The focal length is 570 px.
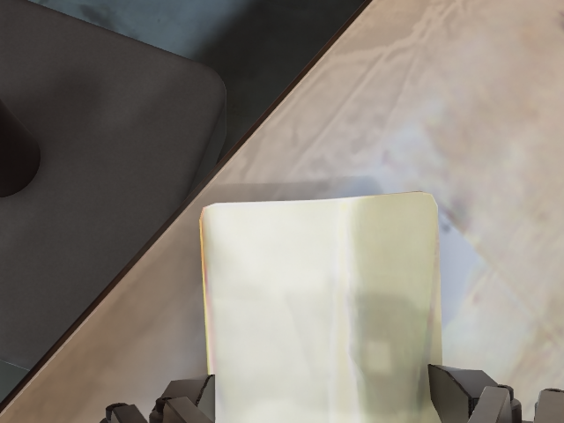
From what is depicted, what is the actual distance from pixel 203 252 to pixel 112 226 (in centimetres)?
72.4

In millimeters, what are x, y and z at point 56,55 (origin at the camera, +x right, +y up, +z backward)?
(-380, 264, -959)

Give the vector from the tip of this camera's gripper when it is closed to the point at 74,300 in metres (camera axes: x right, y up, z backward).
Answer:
(-0.333, -0.071, -0.640)

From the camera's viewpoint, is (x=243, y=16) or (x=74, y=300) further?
(x=243, y=16)

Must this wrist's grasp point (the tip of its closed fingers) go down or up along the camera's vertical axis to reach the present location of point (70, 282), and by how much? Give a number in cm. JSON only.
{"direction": "down", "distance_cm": 4.5}

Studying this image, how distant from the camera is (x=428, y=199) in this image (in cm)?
22.9

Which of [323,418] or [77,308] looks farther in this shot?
[77,308]

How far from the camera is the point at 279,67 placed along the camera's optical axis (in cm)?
127.0

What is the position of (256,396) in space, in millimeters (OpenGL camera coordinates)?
(-9, -67, -205)

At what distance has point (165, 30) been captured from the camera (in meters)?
1.266

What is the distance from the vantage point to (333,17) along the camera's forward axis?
131.2 cm

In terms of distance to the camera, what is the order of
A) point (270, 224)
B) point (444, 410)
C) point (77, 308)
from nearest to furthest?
point (444, 410)
point (270, 224)
point (77, 308)

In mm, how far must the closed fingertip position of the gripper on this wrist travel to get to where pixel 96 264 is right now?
723

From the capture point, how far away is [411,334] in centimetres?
21.5

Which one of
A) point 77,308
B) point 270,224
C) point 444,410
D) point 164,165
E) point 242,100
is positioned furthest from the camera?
point 242,100

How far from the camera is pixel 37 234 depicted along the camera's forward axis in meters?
0.886

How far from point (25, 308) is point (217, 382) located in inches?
29.64

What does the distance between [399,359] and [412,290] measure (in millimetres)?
26

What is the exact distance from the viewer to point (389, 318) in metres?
0.216

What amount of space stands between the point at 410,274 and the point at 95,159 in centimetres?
79.3

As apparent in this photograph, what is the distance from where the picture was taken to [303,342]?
0.692 ft

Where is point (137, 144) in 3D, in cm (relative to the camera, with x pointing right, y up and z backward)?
(-23.8, 11.1, -93.6)

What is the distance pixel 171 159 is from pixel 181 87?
12.9cm

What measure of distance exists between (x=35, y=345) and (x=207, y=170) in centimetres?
41.6

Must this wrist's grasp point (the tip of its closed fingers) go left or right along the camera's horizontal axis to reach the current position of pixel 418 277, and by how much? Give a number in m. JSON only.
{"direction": "right", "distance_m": 0.037}

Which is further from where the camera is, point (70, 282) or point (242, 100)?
point (242, 100)

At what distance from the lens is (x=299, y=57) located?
4.200ft
